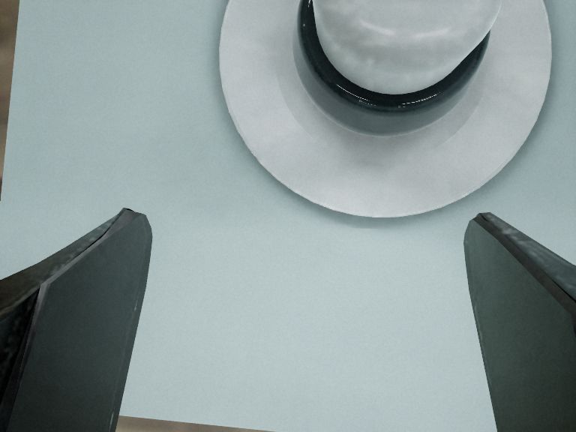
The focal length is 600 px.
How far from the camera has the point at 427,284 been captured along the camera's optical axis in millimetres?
250

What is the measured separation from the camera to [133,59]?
26.0 centimetres

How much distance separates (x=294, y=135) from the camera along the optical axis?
25.1 centimetres

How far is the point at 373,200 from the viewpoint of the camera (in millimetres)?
245

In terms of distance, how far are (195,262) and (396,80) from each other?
12.0 centimetres

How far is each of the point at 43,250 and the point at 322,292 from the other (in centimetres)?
12.2

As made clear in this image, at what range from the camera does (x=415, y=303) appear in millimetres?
251

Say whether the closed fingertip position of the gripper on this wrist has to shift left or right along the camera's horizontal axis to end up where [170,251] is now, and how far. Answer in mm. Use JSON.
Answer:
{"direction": "left", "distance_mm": 54}

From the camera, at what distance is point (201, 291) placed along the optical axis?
0.26 metres

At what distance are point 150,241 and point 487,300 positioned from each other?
8.3 cm

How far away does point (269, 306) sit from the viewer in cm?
25.4

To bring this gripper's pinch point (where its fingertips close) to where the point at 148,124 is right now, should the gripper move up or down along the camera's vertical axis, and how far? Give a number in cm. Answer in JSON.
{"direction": "up", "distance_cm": 3.8}

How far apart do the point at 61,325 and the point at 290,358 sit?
0.16 metres

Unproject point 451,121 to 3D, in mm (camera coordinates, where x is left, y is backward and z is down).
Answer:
(-68, -249, -39)

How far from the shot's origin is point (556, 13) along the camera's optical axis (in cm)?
25.0

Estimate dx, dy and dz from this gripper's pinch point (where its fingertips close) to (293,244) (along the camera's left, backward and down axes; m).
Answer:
(0.001, -0.110, 0.014)

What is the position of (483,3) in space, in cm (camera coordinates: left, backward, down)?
(-5.3, -16.2, -5.7)

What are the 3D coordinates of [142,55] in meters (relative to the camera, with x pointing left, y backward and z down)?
(0.063, -0.260, -0.070)

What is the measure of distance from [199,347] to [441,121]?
0.457 feet

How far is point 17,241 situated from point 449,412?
19.8 centimetres

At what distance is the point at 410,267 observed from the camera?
0.824 feet

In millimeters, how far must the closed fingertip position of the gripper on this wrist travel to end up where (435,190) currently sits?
114
